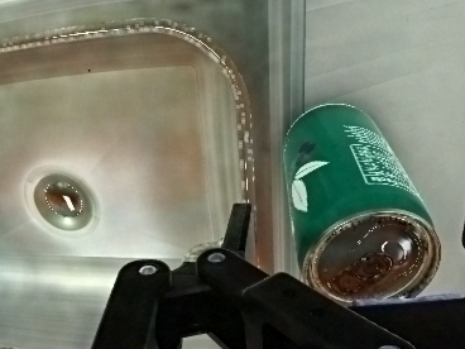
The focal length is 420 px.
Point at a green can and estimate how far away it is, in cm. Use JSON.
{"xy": [370, 213], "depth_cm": 13.8}
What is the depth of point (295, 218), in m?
0.168
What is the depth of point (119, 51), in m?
0.305
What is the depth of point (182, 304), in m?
0.104
